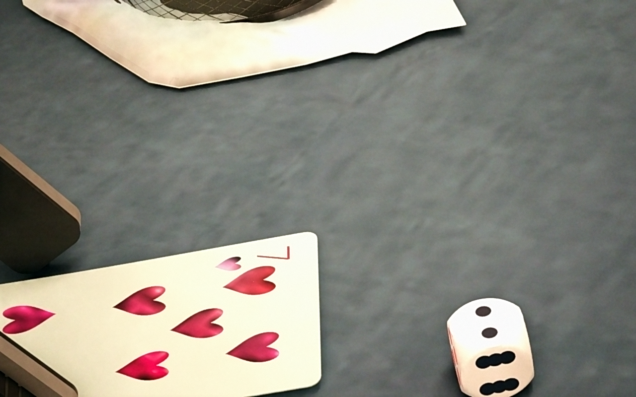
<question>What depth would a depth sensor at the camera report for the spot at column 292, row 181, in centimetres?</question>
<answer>53.4 cm.</answer>
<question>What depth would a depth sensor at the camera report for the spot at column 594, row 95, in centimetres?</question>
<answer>54.3 cm.</answer>
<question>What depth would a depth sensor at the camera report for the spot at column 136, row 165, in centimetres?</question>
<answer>55.1 cm.</answer>
